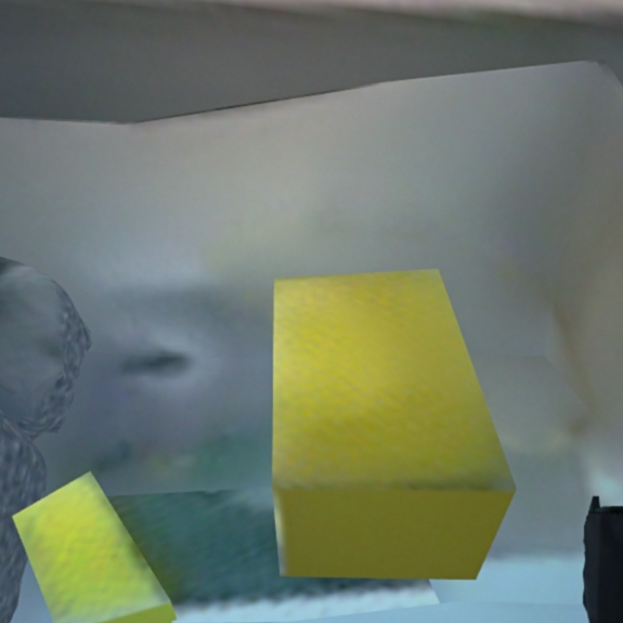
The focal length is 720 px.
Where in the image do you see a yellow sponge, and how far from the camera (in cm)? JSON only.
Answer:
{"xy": [410, 506], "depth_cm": 17.8}

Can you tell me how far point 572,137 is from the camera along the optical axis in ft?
0.728

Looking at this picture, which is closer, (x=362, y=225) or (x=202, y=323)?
(x=362, y=225)

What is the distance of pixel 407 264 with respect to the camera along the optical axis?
0.818 ft

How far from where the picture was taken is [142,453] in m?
0.243

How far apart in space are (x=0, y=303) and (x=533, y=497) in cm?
17.7

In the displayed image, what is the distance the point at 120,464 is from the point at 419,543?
10.7cm

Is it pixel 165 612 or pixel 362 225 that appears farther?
pixel 362 225

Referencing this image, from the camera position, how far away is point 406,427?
0.190 metres

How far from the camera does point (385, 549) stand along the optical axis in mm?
189

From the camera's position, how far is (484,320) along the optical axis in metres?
0.260

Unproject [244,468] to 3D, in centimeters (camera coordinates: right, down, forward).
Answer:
(-2.2, 5.2, 23.8)

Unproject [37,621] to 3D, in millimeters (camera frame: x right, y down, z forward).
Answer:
(-77, 87, 205)

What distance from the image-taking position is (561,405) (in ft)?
0.826

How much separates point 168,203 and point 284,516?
11.2 centimetres

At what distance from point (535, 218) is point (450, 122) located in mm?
45

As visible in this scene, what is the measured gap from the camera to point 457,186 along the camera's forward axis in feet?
0.765

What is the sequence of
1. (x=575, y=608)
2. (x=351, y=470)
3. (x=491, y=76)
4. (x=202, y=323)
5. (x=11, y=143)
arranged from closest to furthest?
(x=575, y=608) < (x=351, y=470) < (x=491, y=76) < (x=11, y=143) < (x=202, y=323)
